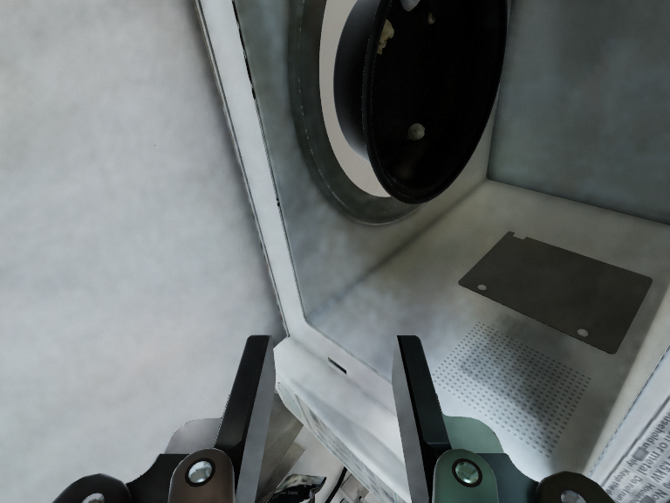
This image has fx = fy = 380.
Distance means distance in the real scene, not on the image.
As the crow flies, the spot at (x=489, y=311) to the spot at (x=271, y=239) is 19.8 centimeters.
The z-distance from the camera to the spot at (x=199, y=64) is 25.1 centimeters.
The range from the camera to the spot at (x=231, y=347) is 36.5 centimeters.
Judging by eye, the spot at (x=489, y=311) is 33.1 centimeters from the camera.
